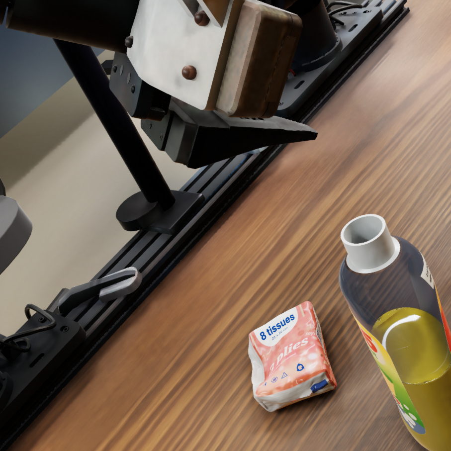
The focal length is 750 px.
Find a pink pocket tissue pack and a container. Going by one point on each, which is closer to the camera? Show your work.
Pink pocket tissue pack: pixel (280, 368), depth ≈ 51.5 cm
Container: pixel (396, 332), depth ≈ 37.3 cm
Compare the depths: 37.3 < 51.5
Answer: container
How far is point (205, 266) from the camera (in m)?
0.682
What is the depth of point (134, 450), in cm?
54.8
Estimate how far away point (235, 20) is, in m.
0.267
